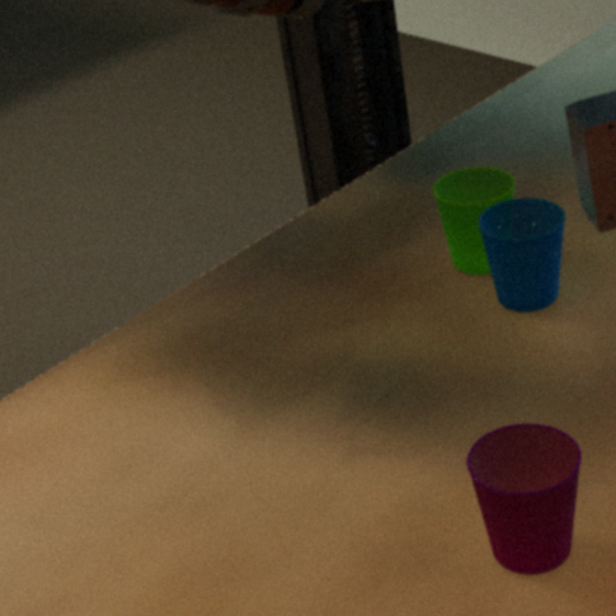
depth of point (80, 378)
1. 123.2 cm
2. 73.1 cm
1. 123.2 cm

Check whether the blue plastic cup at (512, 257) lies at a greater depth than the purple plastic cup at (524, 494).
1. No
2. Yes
2. Yes

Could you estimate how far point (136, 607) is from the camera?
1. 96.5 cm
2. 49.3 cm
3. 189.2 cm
1. 96.5 cm

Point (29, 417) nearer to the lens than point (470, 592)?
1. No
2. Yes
1. No

